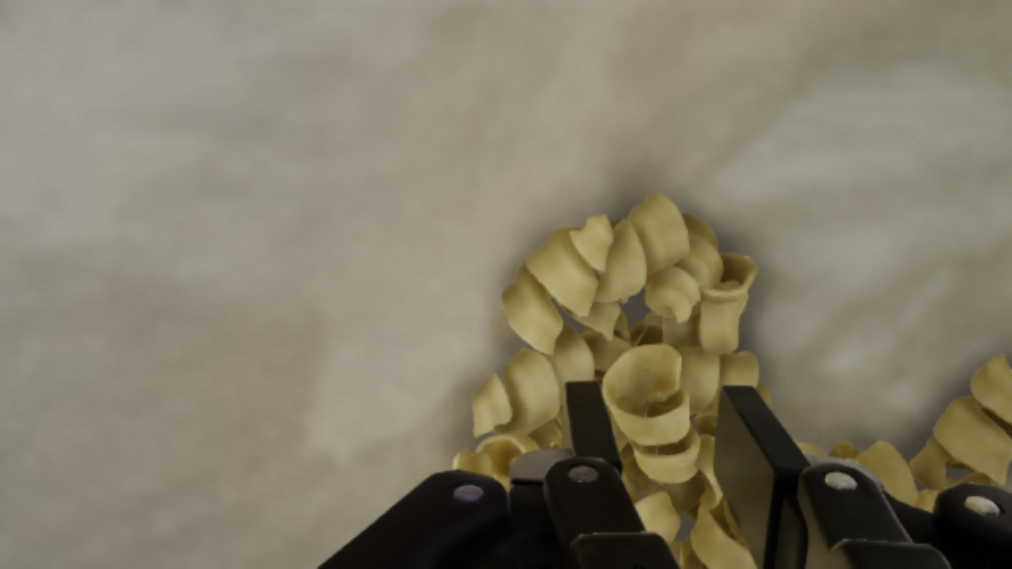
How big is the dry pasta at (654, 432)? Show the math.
True span ~ 3.6 cm
Opposite edges: (635, 347), (666, 483)
Span in the image = sqrt((666 - 635)**2 + (483 - 347)**2) = 139 px
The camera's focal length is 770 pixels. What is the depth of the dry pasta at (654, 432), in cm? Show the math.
Distance = focal length * true span / span in the image = 770 * 3.6 / 139 = 19.9 cm
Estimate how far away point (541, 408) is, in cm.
19.6
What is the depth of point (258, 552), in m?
0.152
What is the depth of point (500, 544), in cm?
11.3
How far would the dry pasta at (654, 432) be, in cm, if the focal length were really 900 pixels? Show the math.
Distance = focal length * true span / span in the image = 900 * 3.6 / 139 = 23.3 cm
